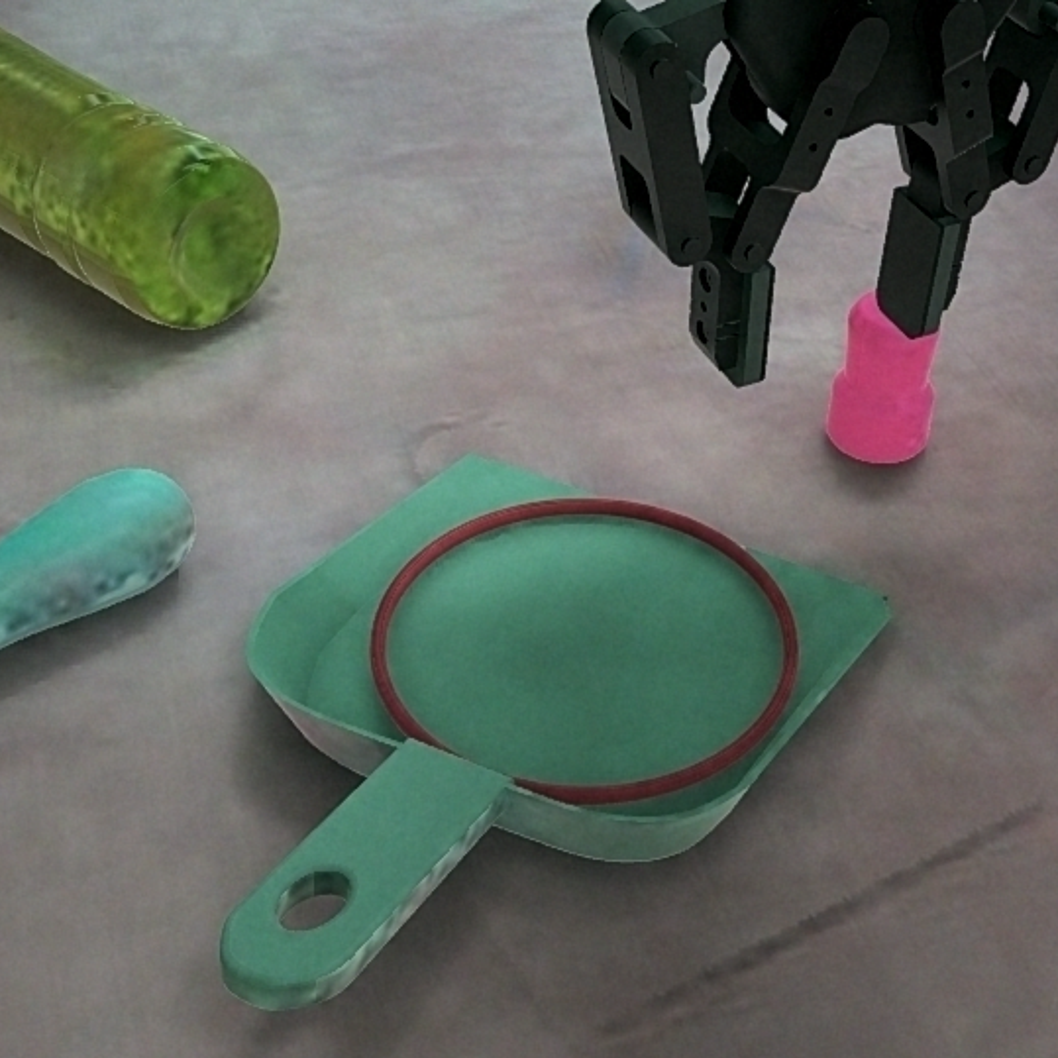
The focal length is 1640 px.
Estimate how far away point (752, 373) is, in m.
0.428
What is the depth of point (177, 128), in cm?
52.5
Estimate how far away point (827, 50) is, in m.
0.368
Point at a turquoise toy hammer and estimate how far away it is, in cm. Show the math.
Location: (87, 542)
Opposite edges: (44, 508), (90, 612)
Apparent span = sqrt((90 - 44)**2 + (612 - 508)**2) = 114 px
True span ~ 3.0 cm
Depth = focal length * true span / apparent span = 1640 * 3.0 / 114 = 43.2 cm
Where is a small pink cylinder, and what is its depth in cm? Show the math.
Location: (876, 419)
Opposite edges: (840, 370), (934, 389)
Apparent span = sqrt((934 - 840)**2 + (389 - 370)**2) = 96 px
True span ~ 3.1 cm
Depth = focal length * true span / apparent span = 1640 * 3.1 / 96 = 53.0 cm
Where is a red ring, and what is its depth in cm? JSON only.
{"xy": [668, 517], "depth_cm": 48.1}
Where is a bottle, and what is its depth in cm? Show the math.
Location: (83, 201)
Opposite edges: (55, 260), (137, 104)
Apparent span = sqrt((137 - 55)**2 + (260 - 104)**2) = 176 px
True span ~ 5.7 cm
Depth = focal length * true span / apparent span = 1640 * 5.7 / 176 = 53.1 cm
